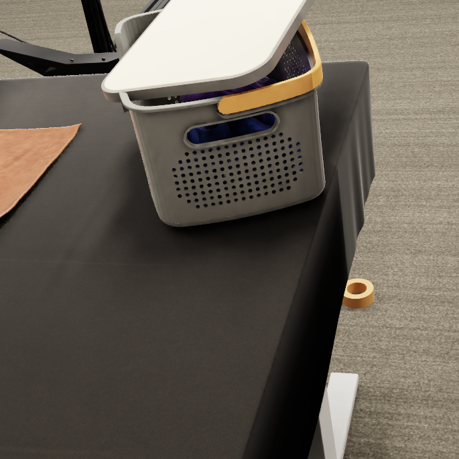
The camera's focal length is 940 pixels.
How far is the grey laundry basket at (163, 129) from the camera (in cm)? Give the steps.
True size ≈ 23.7 cm
Edges: (143, 163), (318, 106)
Apparent size = √((318 - 143)² + (163 - 106)²) = 184 px
Depth = focal length · true size / apparent size = 940 · 23.7 / 184 = 121.1 cm
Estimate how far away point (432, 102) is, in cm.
309.3
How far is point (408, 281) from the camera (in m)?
2.313
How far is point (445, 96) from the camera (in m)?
3.114
